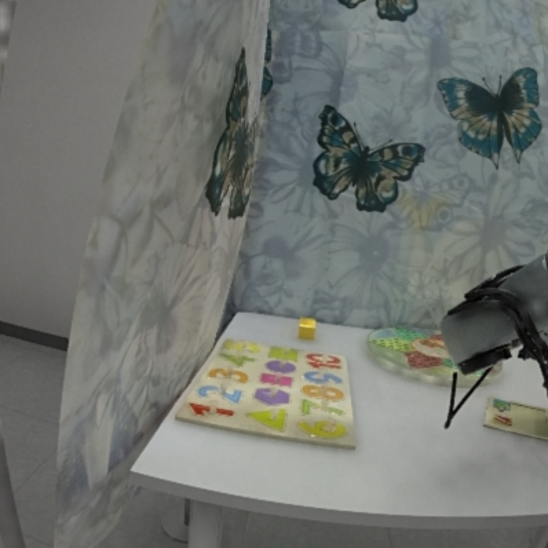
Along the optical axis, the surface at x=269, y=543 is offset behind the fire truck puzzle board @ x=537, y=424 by 637 mm.
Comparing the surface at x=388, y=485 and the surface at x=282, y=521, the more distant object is the surface at x=282, y=521.
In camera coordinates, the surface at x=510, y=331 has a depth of 378 mm.
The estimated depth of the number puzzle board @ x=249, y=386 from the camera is 608 mm.
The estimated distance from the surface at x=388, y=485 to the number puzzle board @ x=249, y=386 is 240 mm.
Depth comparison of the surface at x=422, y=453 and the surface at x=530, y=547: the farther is the surface at x=530, y=547.
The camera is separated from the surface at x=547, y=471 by 458 mm.
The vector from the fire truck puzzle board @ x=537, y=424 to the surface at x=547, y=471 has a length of 128 mm.
